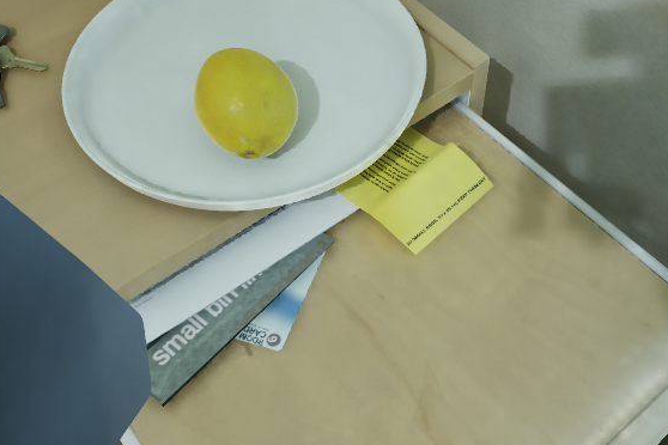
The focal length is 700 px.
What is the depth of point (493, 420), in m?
0.427
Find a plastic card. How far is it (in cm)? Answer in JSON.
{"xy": [266, 329], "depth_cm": 45.7}
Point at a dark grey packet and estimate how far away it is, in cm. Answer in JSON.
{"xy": [192, 347], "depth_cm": 44.6}
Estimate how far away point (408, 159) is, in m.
0.531
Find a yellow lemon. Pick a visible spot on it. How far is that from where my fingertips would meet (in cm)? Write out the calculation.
Where the fingertips would meet: at (417, 351), depth ≈ 9.4 cm
Yellow lemon: at (248, 96), depth ≈ 43.7 cm
Forward = object depth − fingertip depth = 43.7 − 9.4 = 34.3 cm
Right of the fingertips ≈ -10.1 cm
Down from the fingertips ≈ -10.6 cm
Straight-line distance = √(forward² + right² + down²) = √(34.3² + (-10.1)² + (-10.6)²) = 37.3 cm
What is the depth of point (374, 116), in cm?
50.7
